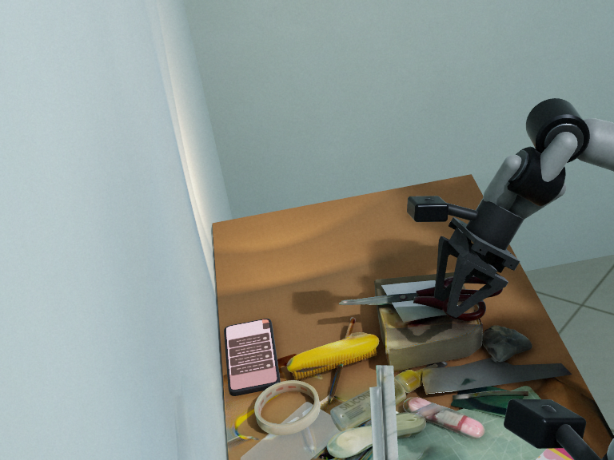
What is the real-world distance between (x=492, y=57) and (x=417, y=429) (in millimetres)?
1316

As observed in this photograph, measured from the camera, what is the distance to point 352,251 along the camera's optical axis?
1.541 meters

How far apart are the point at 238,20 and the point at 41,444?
1820 mm

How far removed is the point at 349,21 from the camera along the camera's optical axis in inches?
86.51

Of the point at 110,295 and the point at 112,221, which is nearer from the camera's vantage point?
the point at 110,295

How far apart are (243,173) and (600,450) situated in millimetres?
1393

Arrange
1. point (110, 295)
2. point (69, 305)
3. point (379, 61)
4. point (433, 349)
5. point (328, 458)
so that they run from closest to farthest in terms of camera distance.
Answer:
point (69, 305) → point (110, 295) → point (328, 458) → point (433, 349) → point (379, 61)

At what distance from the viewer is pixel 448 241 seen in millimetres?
1242

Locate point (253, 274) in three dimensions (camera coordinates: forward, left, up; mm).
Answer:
(1528, 83, -69)

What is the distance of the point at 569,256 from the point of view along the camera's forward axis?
2618 mm

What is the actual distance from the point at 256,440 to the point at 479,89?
1342 millimetres

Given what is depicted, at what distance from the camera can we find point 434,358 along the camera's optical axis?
50.49 inches

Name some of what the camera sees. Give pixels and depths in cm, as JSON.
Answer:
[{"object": "smartphone", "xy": [248, 340], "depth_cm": 137.5}, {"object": "yellow brush", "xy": [365, 346], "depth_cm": 129.8}, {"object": "flat grey sheet", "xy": [489, 370], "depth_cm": 126.1}]

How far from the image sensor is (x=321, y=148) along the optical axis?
2.357 meters

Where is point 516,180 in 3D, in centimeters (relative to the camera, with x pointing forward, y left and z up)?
(115.0, -24.7, 5.8)

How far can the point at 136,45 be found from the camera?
108.8 centimetres

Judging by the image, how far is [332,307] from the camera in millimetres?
1426

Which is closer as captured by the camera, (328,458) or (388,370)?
(388,370)
